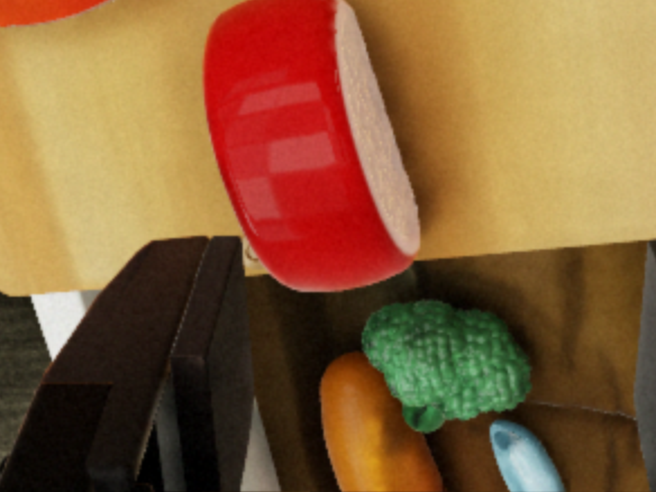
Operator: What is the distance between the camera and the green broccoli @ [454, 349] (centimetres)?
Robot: 38.0 cm.
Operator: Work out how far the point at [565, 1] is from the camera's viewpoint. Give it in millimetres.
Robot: 245 mm.
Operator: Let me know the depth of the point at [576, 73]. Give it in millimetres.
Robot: 251 mm.
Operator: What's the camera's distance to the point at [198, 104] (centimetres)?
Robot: 26.8 cm.
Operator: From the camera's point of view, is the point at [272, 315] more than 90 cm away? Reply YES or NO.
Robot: NO.
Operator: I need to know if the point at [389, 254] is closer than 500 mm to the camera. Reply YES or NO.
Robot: YES.
